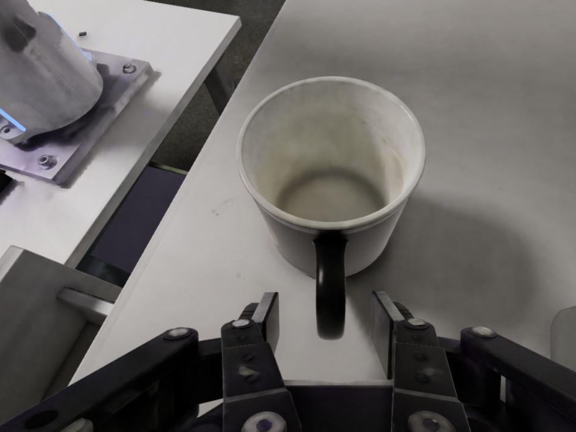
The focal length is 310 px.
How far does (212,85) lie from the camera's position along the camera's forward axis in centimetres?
65.3

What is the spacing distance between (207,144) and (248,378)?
0.24 metres

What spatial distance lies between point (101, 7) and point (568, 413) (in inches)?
34.72

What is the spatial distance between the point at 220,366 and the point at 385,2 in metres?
0.39

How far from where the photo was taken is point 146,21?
2.083 ft

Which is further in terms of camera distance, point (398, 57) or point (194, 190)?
point (398, 57)

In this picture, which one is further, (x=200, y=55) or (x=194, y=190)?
(x=200, y=55)

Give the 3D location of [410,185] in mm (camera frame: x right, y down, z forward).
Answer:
(54, -13, 134)

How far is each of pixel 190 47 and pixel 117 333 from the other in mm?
535

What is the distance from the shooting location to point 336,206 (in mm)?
225

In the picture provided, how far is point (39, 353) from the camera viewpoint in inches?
14.64

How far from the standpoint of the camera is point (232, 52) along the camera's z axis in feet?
5.64

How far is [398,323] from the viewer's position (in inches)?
3.99

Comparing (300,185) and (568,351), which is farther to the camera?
(300,185)

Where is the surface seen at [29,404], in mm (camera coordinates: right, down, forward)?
(-284, 208, 375)

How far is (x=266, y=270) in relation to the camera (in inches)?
8.62

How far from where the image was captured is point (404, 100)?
0.27 metres
